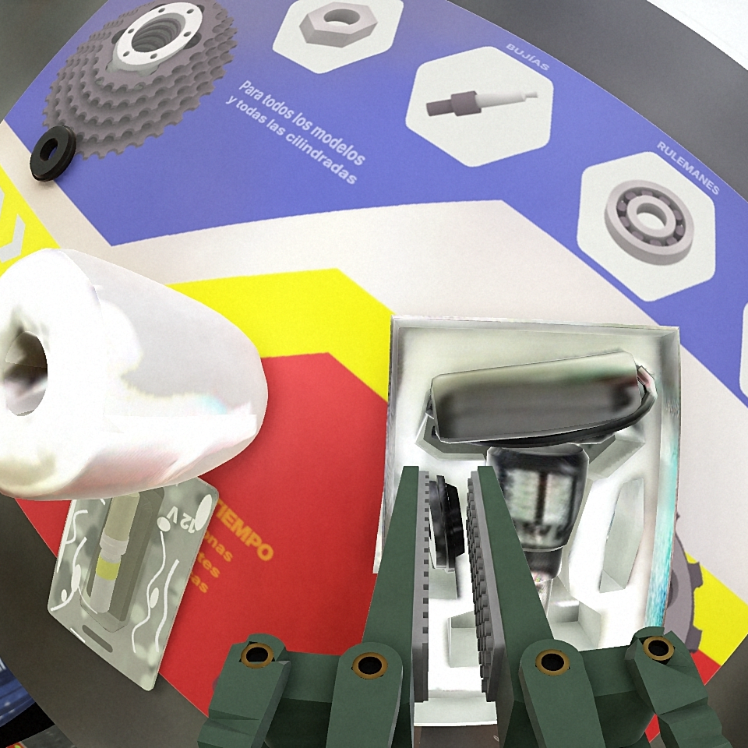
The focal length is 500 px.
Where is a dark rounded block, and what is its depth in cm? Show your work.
Location: (610, 406)
Edges: (536, 362), (547, 446)
Apparent size = √((547 - 536)² + (446 - 362)²) = 85 px
Actual size ≈ 2.8 cm
Distance from the camera = focal length × actual size / apparent size = 500 × 2.8 / 85 = 16.5 cm
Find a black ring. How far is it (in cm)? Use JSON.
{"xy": [63, 135], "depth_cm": 22.9}
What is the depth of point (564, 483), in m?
0.159
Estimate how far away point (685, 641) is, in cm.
19.3
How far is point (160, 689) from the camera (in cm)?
20.6
